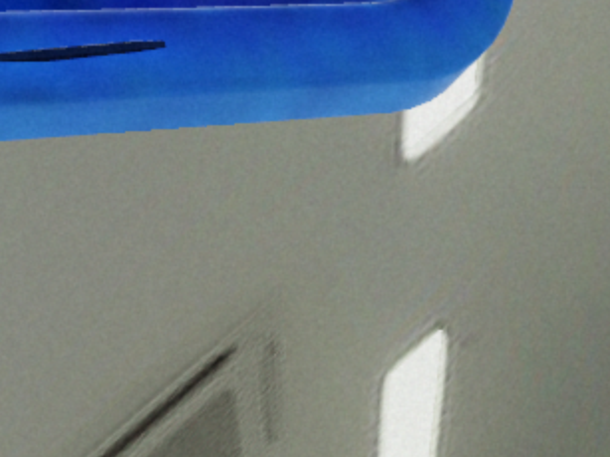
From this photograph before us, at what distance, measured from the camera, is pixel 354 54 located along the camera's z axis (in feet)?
0.718

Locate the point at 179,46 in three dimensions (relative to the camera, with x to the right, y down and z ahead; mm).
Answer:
(-15, -22, 203)

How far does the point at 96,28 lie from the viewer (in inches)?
7.72

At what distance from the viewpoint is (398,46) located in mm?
224

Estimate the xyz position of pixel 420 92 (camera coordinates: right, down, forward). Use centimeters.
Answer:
(1.5, -1.8, 23.0)

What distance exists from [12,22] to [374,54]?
0.171 feet

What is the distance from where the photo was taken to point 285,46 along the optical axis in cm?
21.2

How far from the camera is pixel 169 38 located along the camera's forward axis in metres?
0.202

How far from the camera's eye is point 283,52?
8.34 inches

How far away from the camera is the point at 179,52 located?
0.202 metres

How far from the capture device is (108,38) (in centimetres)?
19.7

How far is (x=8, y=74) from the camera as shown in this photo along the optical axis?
0.187m

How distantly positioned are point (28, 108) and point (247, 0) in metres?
0.077

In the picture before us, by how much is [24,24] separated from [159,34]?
0.71 inches

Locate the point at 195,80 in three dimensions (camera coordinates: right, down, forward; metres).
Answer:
(-0.013, -0.018, 0.203)

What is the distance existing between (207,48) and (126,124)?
1.3 centimetres
